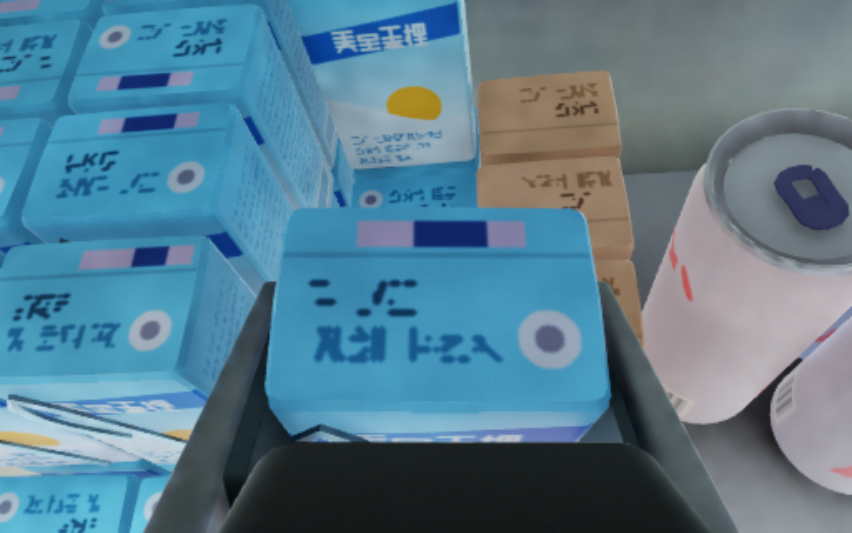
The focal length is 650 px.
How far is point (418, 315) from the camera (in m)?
0.099
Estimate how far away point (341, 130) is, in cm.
24.0
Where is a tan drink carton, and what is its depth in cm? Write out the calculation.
Pixel: (523, 130)
Edges: (477, 122), (616, 113)
Size in pixels = sqrt((616 - 477)**2 + (122 - 113)**2) = 139 px
Real size ~ 5.0 cm
Distance from the camera = focal length * real size / size in pixels = 650 * 5.0 / 139 = 23.4 cm
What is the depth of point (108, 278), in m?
0.146
